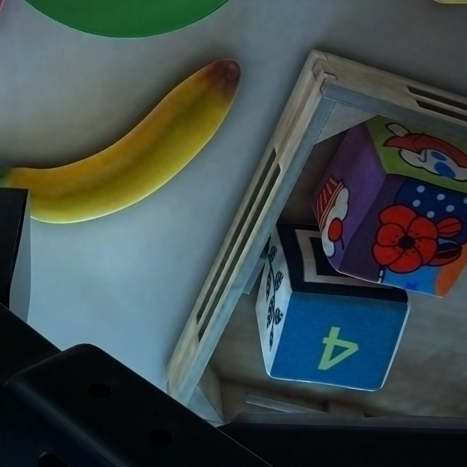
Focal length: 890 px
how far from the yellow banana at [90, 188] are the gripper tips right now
392 mm.
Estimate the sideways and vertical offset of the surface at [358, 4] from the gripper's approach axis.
123 mm right and 44 mm down.
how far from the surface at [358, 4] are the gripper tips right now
401 mm.
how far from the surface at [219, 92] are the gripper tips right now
364 mm.
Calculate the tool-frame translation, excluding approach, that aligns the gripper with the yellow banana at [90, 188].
42 mm left and 153 mm down.
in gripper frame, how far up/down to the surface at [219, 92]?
89 mm down.
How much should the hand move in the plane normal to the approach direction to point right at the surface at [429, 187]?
154 mm right and 131 mm down.
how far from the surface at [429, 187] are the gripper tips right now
364 mm.
